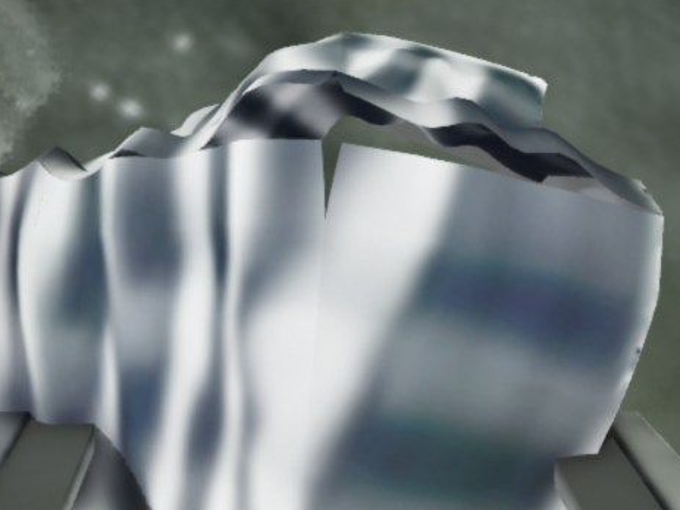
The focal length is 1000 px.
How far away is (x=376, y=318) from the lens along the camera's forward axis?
0.336 feet

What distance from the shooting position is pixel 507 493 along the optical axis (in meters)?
0.105

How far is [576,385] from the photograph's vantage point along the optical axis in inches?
4.21

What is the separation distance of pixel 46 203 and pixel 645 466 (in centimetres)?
7.0

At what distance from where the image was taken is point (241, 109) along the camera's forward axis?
0.397 feet

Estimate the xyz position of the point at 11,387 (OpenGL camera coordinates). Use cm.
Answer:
(-3.8, -1.5, -11.5)

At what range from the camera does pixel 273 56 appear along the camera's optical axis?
0.168m

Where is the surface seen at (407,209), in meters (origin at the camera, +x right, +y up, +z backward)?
(0.007, 0.005, -0.103)

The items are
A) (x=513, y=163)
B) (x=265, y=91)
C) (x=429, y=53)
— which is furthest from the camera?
(x=429, y=53)

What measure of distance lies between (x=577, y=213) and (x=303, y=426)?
0.036 meters

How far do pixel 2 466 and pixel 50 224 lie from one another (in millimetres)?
27

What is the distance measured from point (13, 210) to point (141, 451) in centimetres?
3.2

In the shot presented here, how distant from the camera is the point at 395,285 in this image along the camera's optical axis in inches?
4.02

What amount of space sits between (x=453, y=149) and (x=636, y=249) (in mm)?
80

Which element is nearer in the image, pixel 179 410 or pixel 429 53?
pixel 179 410

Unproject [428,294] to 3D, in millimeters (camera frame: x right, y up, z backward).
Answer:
(9, -4, -102)

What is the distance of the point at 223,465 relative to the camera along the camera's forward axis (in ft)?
0.339

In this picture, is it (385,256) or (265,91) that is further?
(265,91)

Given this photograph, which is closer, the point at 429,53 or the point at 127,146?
the point at 127,146

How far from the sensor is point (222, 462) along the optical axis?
0.339 ft

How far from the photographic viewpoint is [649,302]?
0.109 m

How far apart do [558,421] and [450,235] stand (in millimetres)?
23

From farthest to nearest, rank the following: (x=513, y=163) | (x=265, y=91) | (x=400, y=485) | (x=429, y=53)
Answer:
(x=429, y=53), (x=513, y=163), (x=265, y=91), (x=400, y=485)
